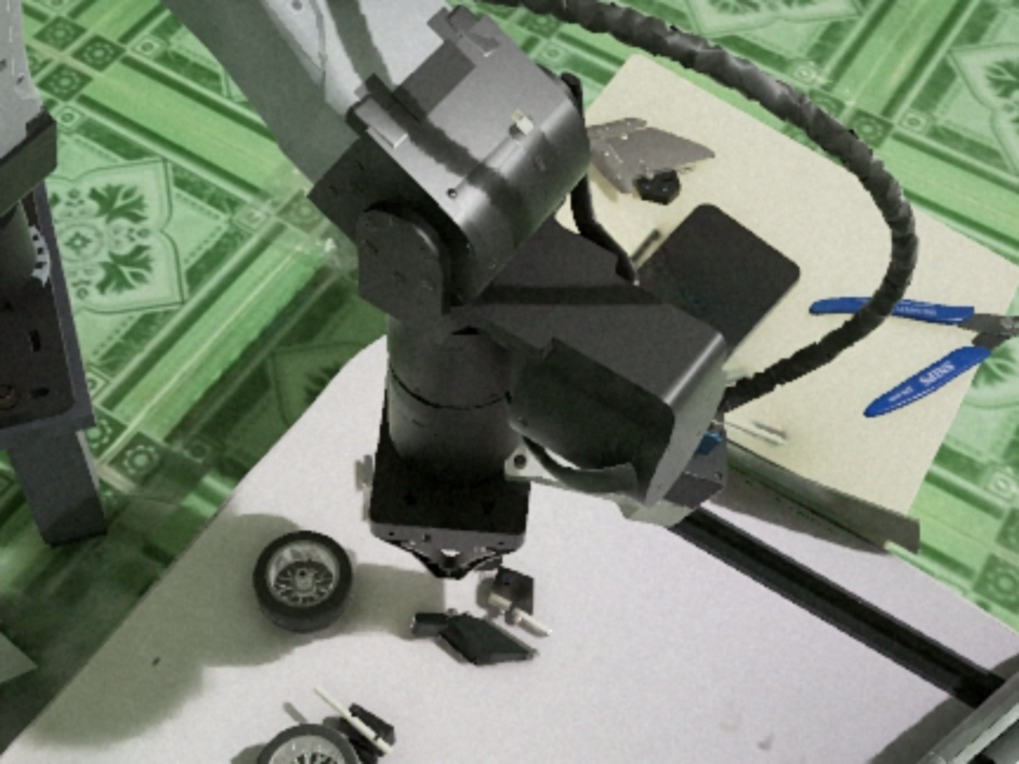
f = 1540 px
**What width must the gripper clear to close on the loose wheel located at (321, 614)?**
0.050 meters

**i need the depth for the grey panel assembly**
0.981 meters

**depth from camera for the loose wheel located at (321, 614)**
0.747 meters

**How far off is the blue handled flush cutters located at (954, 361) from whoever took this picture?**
0.894 meters

